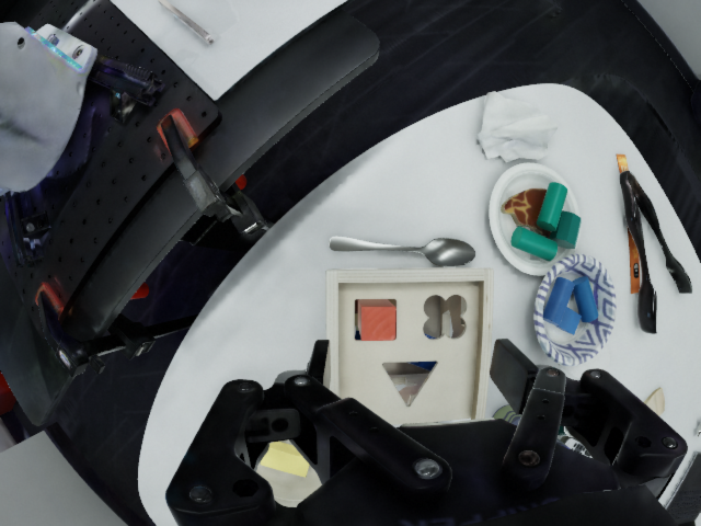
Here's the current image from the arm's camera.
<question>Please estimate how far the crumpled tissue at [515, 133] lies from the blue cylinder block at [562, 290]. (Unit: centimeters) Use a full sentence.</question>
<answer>The blue cylinder block at [562, 290] lies at a distance from the crumpled tissue at [515, 133] of about 21.5 centimetres.</answer>
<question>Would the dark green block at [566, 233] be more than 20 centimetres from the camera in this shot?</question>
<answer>Yep.</answer>
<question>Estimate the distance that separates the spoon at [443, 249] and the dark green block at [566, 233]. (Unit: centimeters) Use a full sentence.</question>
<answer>distance from the spoon at [443, 249] to the dark green block at [566, 233] is roughly 16.9 centimetres</answer>
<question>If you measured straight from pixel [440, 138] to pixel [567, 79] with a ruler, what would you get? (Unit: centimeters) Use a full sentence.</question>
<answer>Pixel [567, 79] lies at a distance from pixel [440, 138] of about 138.7 centimetres.</answer>
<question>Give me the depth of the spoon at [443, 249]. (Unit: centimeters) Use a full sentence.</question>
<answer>The camera sees the spoon at [443, 249] at a depth of 40.3 centimetres.</answer>
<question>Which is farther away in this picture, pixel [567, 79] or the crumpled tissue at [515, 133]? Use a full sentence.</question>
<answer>Between pixel [567, 79] and the crumpled tissue at [515, 133], the object deeper in the scene is pixel [567, 79].</answer>
